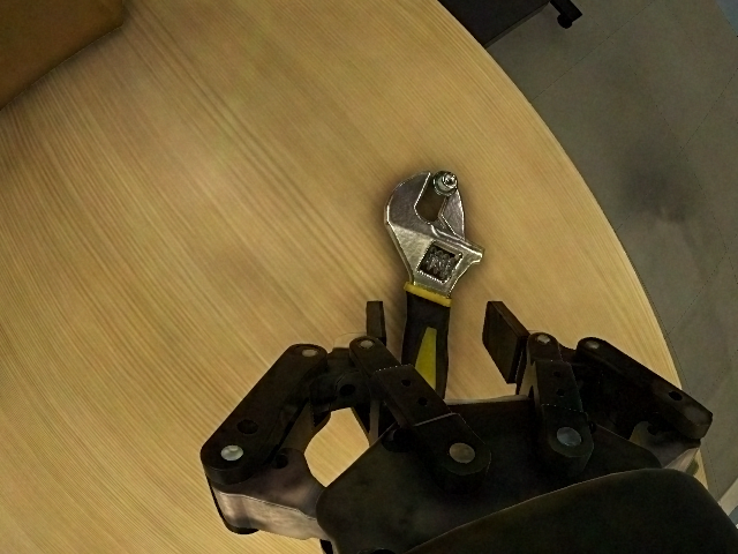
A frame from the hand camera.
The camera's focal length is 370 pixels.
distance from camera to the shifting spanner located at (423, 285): 19.5 cm
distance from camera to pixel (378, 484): 6.8 cm
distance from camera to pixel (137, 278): 20.1 cm
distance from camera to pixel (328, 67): 18.8 cm
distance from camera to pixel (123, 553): 23.3 cm
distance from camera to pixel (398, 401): 8.6 cm
